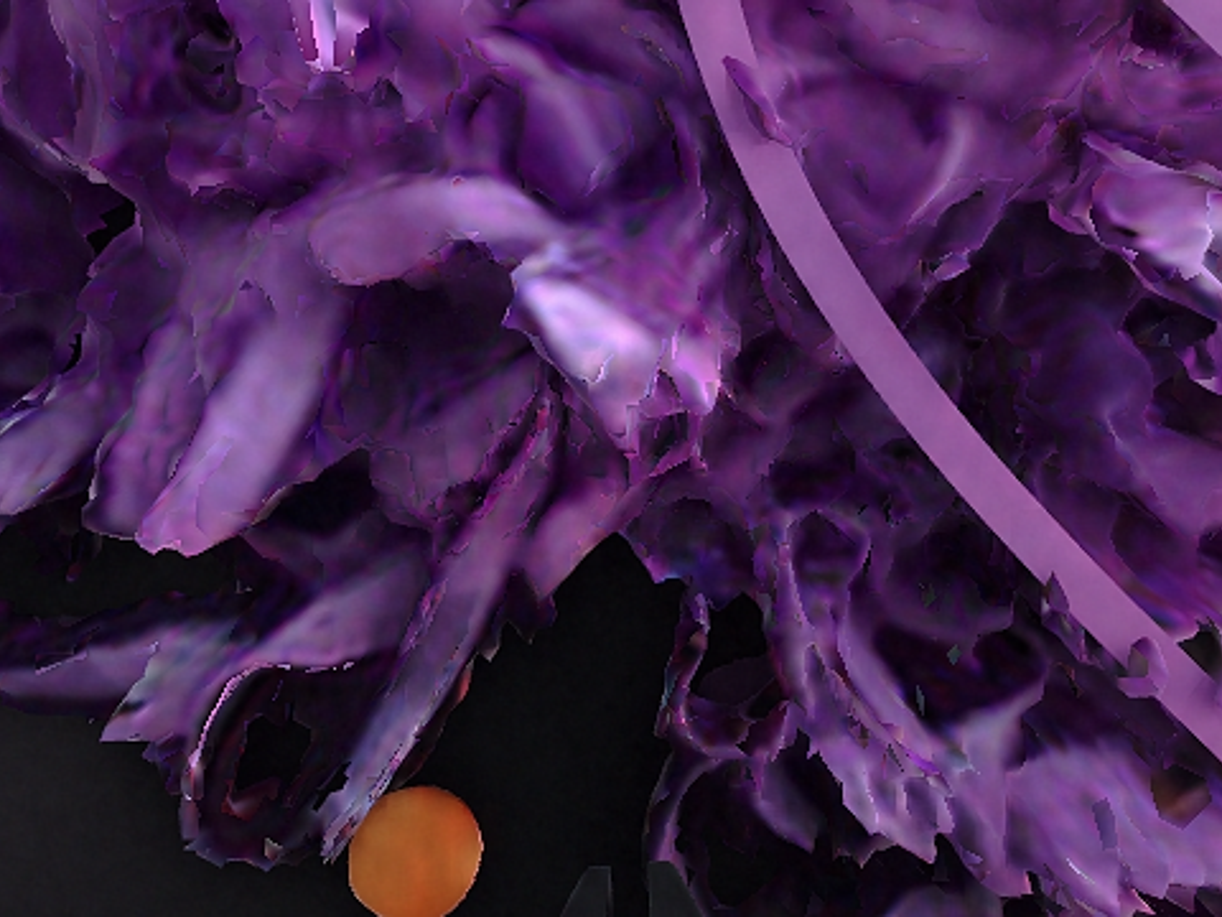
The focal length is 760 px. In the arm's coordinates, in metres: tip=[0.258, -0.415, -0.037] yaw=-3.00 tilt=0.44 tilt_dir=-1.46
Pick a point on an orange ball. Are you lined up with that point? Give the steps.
Orange ball: at (403, 862)
Spot straight below the gripper: (629, 812)
Error right in the image ≈ -0.038 m
Error up in the image ≈ -0.002 m
Image right, in the arm's axes = (cos(yaw), sin(yaw)) = (cos(-3.00), sin(-3.00)) = (-0.990, -0.141)
Image up, in the arm's axes = (-sin(yaw), cos(yaw)) = (0.141, -0.990)
Move = error right × image right + error up × image up = -0.038 × (-0.990, -0.141) + (-0.002) × (0.141, -0.990) = (0.037, 0.007) m
Goal = tip + move = (0.258, -0.415) + (0.037, 0.007) = (0.295, -0.408) m
Length of the move = √(0.037² + 0.007²) = 0.038 m
Lined up (within 0.02 m)? 0.038 ≥ 0.02, so no
